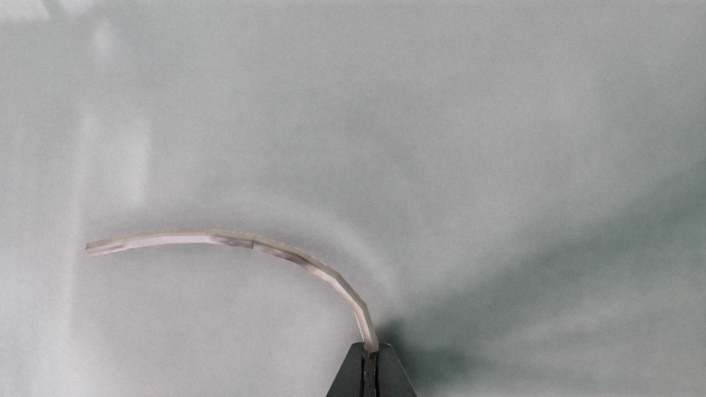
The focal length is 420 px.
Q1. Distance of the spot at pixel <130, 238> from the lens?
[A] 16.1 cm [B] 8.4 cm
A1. B

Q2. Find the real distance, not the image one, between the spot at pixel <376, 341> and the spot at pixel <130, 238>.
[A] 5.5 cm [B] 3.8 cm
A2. A

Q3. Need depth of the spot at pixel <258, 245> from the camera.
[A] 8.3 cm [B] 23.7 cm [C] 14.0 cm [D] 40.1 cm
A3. A

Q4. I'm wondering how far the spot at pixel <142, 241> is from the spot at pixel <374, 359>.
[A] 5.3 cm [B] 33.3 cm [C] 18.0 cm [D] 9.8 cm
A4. A

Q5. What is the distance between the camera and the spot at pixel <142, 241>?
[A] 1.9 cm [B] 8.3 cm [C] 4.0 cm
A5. B

